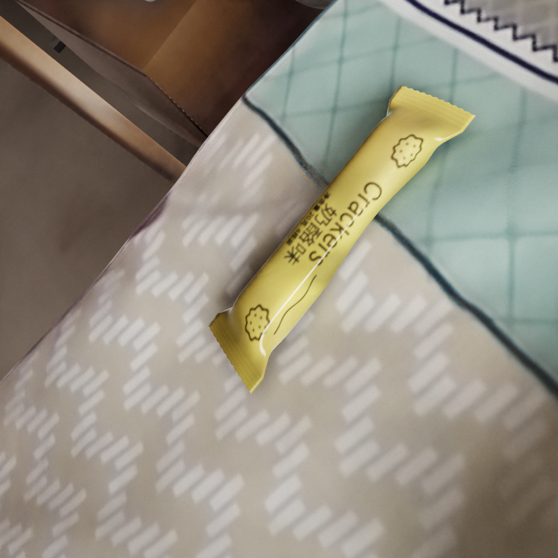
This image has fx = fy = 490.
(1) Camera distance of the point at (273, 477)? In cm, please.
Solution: 17.4 cm
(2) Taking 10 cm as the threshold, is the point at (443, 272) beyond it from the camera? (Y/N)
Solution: Y
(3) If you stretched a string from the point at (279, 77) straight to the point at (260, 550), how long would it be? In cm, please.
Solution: 20.4 cm
